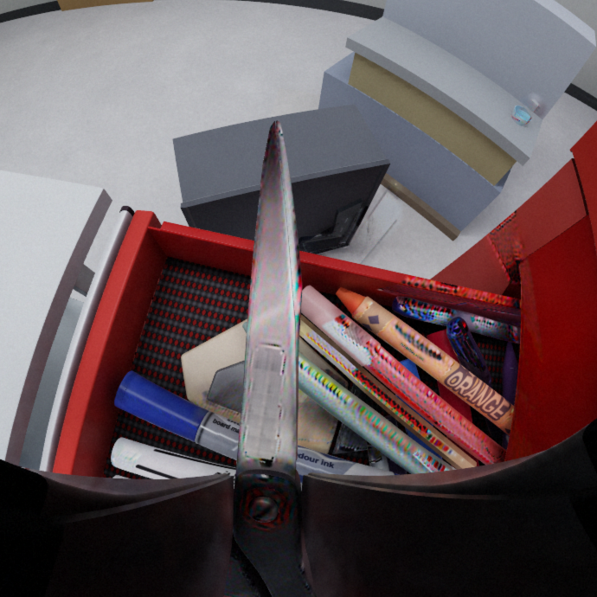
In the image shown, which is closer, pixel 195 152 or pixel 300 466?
pixel 300 466

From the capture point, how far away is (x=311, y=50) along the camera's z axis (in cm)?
149.7

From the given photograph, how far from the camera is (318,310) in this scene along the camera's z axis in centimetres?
13.9

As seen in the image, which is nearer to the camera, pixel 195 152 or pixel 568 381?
pixel 568 381

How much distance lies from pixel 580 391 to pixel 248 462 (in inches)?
4.36

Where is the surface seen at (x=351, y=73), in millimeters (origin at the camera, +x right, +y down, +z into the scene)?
(197, -731, 964)

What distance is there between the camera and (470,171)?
3.194 feet

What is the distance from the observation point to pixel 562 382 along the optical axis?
0.101m

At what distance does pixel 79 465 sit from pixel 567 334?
0.645ft

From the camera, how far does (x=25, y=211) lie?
0.214 metres

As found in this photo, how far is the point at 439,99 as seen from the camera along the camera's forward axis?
826mm

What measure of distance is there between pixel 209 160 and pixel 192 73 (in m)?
1.111

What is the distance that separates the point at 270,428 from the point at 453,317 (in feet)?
0.356

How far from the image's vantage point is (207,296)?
0.531 ft

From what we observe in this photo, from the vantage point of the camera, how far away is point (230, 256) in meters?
0.146

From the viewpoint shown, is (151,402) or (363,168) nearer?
(151,402)

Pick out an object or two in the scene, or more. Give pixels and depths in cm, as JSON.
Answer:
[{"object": "pinkish red marker", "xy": [407, 386], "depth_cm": 13.5}, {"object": "orange crayon marker", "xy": [440, 361], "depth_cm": 13.8}, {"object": "pencil", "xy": [436, 436], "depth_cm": 13.3}, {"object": "light green marker", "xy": [349, 403], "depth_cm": 13.5}, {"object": "marker pen", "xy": [142, 394], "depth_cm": 12.9}]

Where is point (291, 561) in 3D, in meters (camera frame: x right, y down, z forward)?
(0.000, 0.064, 0.067)
